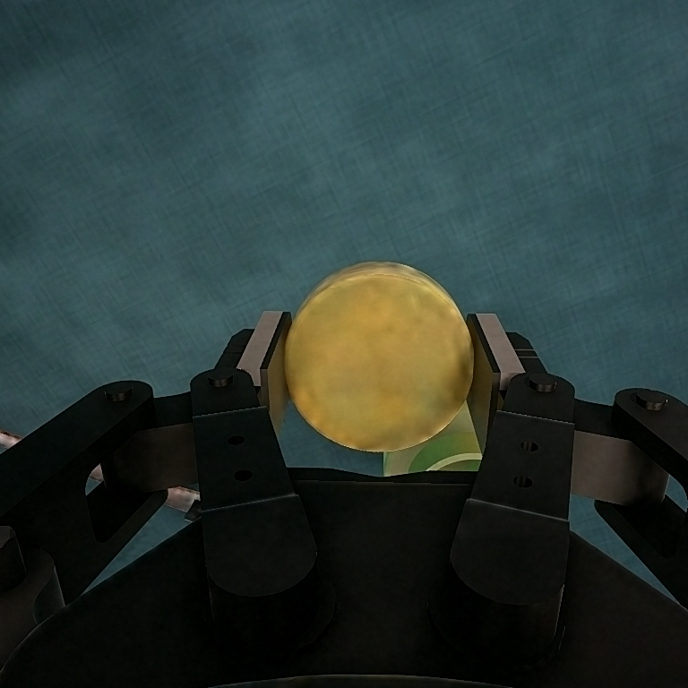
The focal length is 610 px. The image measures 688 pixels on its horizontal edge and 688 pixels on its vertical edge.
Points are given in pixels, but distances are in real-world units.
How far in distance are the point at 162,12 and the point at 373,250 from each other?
4.19 inches

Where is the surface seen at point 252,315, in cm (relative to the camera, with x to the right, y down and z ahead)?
(-3.7, -1.1, 24.2)

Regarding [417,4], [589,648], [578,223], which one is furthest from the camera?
[578,223]

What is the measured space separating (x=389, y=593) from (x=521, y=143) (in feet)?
0.598

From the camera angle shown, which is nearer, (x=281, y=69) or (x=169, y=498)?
(x=281, y=69)

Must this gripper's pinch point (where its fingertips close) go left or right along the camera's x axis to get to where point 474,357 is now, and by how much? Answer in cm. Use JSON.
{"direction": "right", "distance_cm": 2.3}

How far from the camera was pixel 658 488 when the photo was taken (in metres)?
0.111

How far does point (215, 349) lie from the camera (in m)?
0.248

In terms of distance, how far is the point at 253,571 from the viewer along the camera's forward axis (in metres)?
0.064

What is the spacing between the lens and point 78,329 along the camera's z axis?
0.246 meters

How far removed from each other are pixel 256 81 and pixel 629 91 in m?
0.126

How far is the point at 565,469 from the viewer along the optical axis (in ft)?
0.275

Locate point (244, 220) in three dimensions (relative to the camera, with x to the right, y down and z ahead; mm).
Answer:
(-37, -46, 227)

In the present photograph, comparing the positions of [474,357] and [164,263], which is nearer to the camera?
[474,357]

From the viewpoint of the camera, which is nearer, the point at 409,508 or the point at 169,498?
the point at 409,508

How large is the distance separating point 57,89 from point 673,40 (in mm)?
207

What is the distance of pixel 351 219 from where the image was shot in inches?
8.88

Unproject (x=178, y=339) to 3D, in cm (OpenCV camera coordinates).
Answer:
(-6.7, -0.2, 24.7)

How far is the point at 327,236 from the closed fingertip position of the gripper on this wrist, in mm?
83

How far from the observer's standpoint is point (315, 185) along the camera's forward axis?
0.221 metres

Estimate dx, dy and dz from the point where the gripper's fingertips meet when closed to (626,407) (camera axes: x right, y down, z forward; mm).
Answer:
(42, 9, -50)

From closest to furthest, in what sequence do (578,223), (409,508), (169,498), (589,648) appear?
(589,648) → (409,508) → (578,223) → (169,498)

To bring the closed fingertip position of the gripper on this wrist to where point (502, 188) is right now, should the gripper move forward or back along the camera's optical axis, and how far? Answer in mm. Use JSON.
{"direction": "forward", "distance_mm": 60}

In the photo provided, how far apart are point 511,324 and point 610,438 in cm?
13.4

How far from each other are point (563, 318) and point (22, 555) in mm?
205

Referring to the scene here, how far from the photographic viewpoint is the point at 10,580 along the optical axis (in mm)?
81

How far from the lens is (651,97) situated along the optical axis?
206 mm
